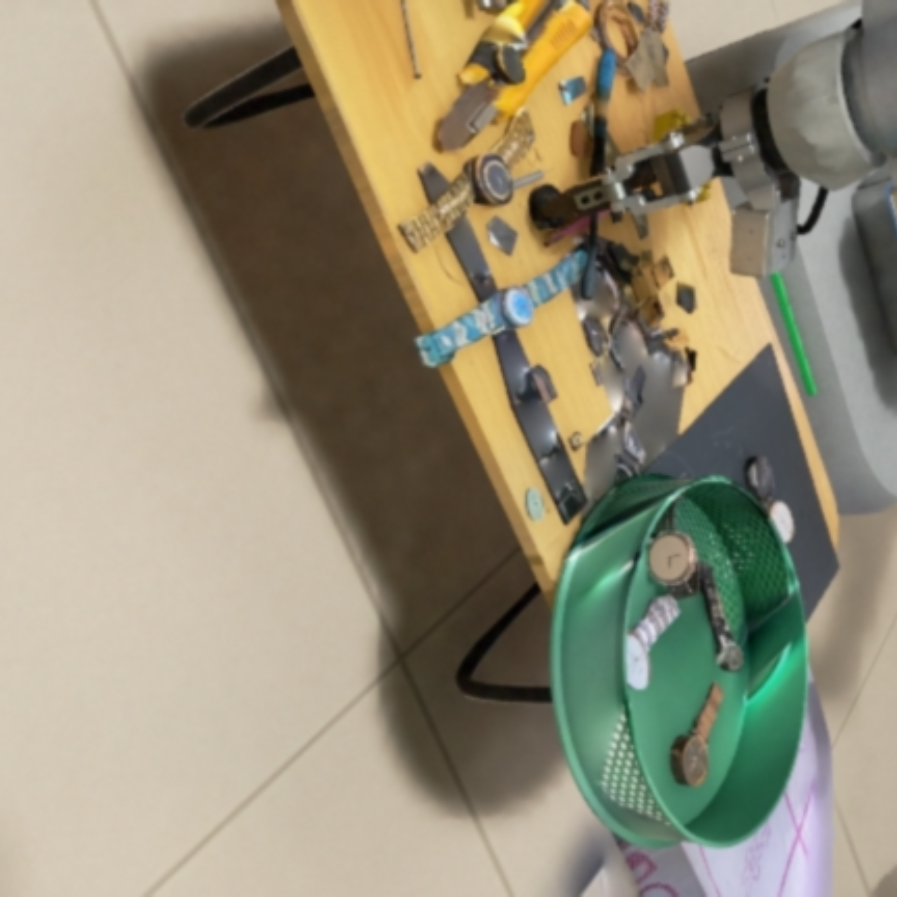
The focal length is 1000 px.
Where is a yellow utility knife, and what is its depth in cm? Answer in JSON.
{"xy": [549, 32], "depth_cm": 69.5}
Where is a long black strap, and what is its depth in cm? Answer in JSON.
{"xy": [549, 453], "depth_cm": 66.1}
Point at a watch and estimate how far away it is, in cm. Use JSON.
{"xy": [692, 756], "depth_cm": 72.7}
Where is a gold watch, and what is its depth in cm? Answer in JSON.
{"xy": [420, 229], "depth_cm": 58.8}
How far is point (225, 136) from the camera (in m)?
0.794
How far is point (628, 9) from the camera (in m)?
0.792
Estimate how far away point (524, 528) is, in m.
0.644
